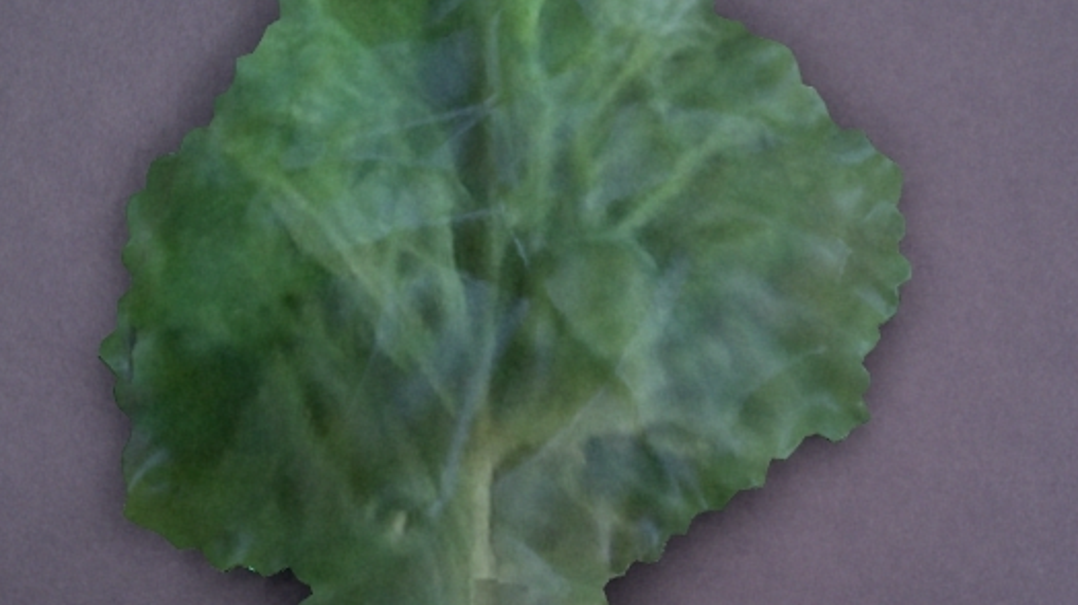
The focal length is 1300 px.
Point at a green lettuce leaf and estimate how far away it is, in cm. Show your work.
Position in the image: (449, 210)
Endpoints: (144, 187), (695, 515)
Size in the image = sqrt((695 - 144)^2 + (515 - 187)^2) = 641 px
Physical size: about 10.1 cm
Depth = focal length * physical size / size in the image = 1300 * 10.1 / 641 = 20.5 cm
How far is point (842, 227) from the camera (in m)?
0.21
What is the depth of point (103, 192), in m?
0.21
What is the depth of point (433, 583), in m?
0.19
